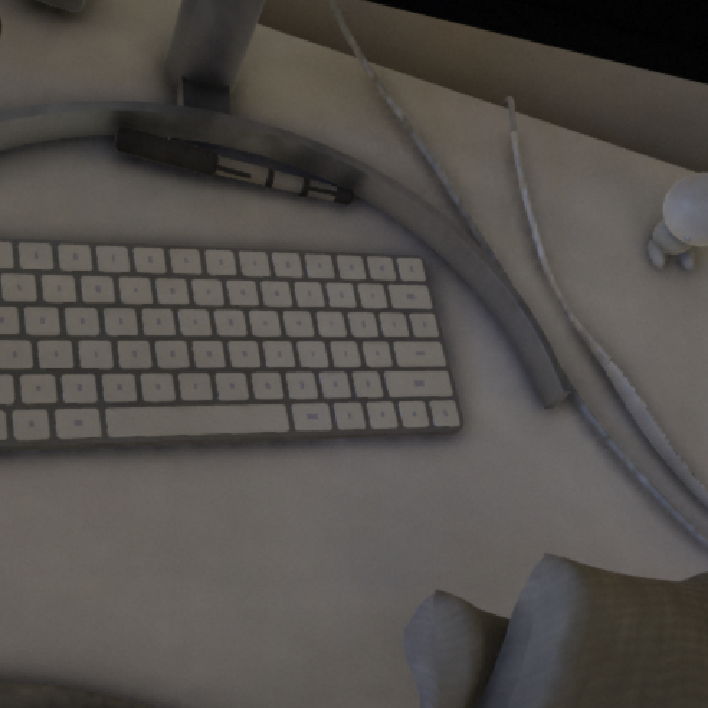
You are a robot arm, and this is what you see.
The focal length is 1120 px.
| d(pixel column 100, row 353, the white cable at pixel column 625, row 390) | 30.7cm. |
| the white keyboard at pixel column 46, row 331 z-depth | 55.1cm. |
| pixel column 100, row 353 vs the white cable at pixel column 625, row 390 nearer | Pixel column 100, row 353. |
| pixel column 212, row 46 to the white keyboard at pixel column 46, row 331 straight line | 19.4cm. |
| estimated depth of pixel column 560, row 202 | 74.1cm. |
